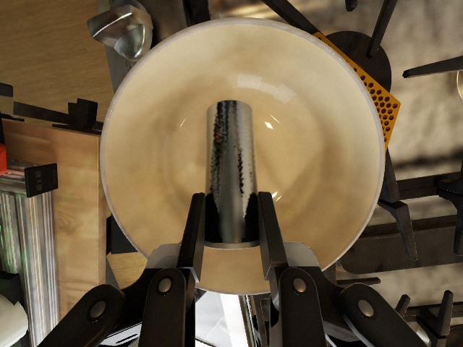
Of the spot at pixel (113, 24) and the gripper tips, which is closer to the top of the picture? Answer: The spot at pixel (113, 24) is closer to the top edge than the gripper tips.
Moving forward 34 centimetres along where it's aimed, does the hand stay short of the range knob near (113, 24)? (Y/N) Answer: N.
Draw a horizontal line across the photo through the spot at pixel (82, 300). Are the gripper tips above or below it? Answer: In the photo, the gripper tips are above the spot at pixel (82, 300).
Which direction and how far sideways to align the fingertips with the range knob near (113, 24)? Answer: 10.5 centimetres left to line up with the range knob near (113, 24).
